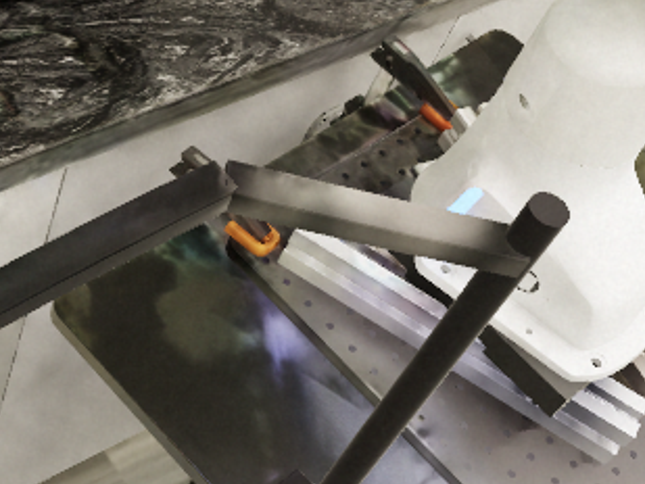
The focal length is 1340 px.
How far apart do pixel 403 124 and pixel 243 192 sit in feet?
2.037

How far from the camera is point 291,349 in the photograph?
3.536ft

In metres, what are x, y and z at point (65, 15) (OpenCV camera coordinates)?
(-0.224, -0.199, 1.164)

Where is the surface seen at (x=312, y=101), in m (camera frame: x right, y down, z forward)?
(-0.011, -0.139, 1.344)

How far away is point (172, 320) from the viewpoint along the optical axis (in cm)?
105.6

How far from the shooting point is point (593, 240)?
101.3 cm

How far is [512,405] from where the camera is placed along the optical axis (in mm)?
1096

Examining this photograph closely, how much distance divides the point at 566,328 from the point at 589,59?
0.223m

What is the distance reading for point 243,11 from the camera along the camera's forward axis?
48.78 inches

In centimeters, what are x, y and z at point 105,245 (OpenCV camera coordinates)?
(-10.1, 0.1, 62.4)

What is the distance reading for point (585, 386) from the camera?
108.3 centimetres

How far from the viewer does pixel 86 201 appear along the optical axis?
3.941 ft

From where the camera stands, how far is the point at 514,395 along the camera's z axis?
108.7 cm

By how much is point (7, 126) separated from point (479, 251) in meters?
0.508

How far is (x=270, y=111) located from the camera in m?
1.302
